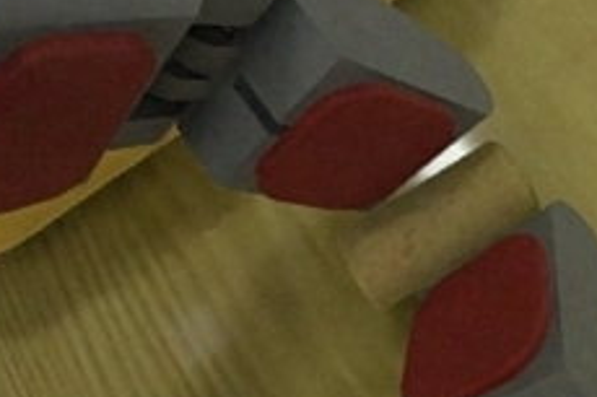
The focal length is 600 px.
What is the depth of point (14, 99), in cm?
4.9
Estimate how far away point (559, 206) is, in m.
0.106
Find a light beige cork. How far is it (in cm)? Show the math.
Position in the image: (481, 203)
Endpoints: (353, 277), (523, 172)
Apparent size = √((523 − 353)² + (277 − 172)²) = 200 px
Real size ≈ 4.0 cm
Distance from the camera = focal length × real size ÷ apparent size = 600 × 4.0 ÷ 200 = 12.0 cm
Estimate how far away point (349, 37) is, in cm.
8.8
